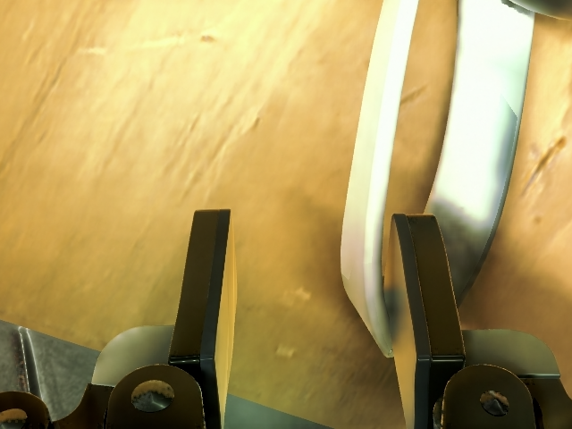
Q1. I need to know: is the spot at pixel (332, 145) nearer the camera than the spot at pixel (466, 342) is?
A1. No

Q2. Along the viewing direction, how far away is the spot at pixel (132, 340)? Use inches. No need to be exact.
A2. Around 5 inches

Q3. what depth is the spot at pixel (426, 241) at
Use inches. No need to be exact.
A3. Around 5 inches

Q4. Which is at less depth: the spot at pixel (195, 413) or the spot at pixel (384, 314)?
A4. The spot at pixel (195, 413)

